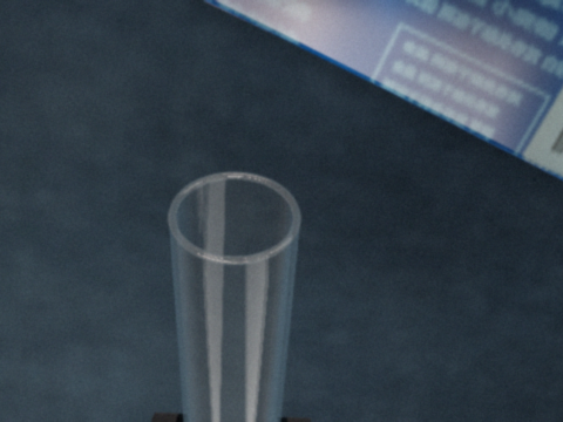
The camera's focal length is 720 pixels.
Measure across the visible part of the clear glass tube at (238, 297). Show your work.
Real size: about 1.9 cm
Opposite edges: (174, 297), (293, 297)
Apparent size = 293 - 174 = 119 px
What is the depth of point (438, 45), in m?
0.182
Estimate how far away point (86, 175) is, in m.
0.248
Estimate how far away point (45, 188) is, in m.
0.249
